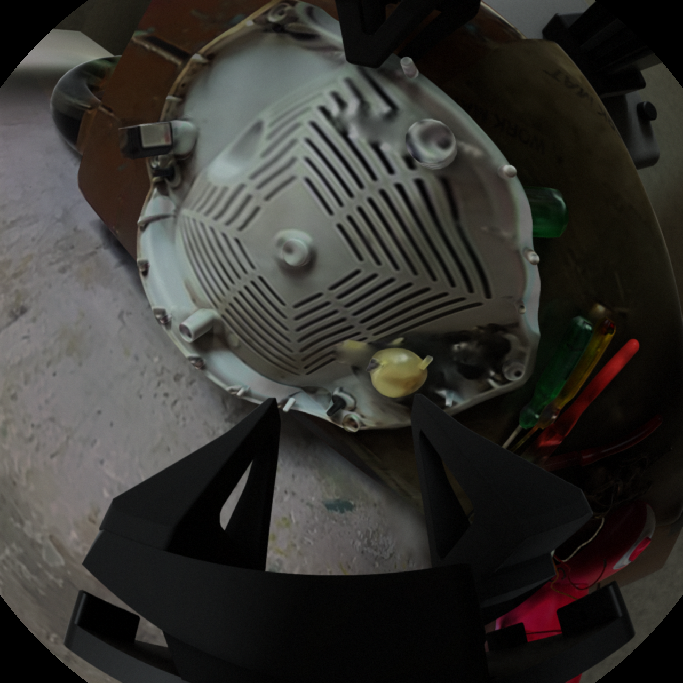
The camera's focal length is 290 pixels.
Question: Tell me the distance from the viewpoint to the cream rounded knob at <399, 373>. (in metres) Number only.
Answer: 0.186

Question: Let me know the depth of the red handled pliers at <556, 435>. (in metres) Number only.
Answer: 0.210

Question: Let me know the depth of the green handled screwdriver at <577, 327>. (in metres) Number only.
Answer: 0.157

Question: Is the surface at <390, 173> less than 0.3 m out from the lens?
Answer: yes

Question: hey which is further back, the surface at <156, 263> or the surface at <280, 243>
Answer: surface at <156, 263>

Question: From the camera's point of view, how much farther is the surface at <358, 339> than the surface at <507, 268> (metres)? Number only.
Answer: 0.069

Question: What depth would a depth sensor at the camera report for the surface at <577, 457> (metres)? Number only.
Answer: 0.216

